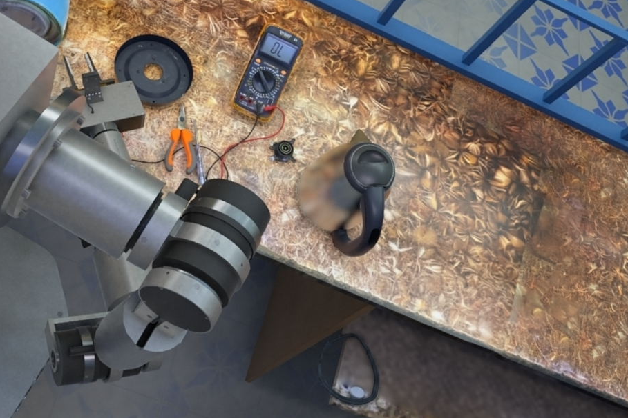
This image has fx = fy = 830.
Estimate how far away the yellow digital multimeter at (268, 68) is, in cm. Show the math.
Actual span ≈ 18.8 cm
Edges: (247, 115), (287, 29)
Span in pixels = √((287 − 247)² + (115 − 29)²) = 95 px
Distance from the camera = focal length × actual span ÷ span in pixels = 830 × 18.8 ÷ 95 = 164.3 cm
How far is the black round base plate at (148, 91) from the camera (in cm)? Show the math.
Actual span ≈ 15.5 cm
Edges: (123, 43), (184, 95)
Span in pixels = √((184 − 123)² + (95 − 43)²) = 80 px
Distance from the camera = focal length × actual span ÷ span in pixels = 830 × 15.5 ÷ 80 = 160.8 cm
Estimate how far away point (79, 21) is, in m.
1.62
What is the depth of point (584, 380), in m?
1.69
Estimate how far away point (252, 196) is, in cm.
96.5
